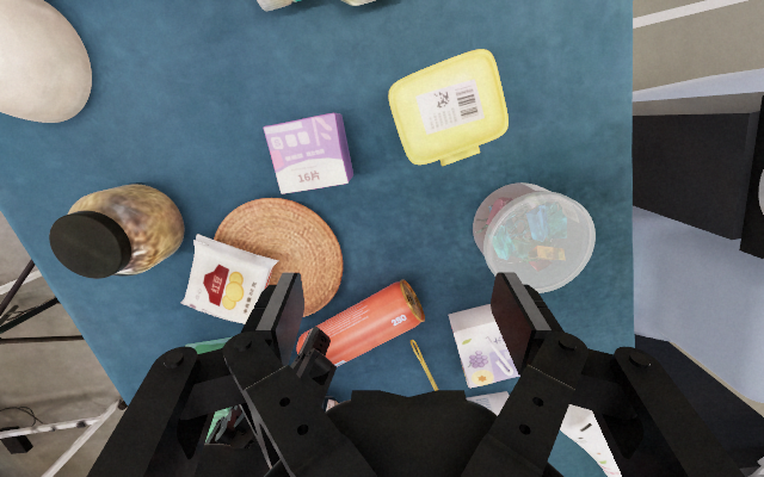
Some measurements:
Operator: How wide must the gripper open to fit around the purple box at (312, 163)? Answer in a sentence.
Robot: I'd estimate 0.076 m.
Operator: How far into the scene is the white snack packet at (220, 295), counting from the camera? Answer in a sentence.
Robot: I'd say 0.373 m.
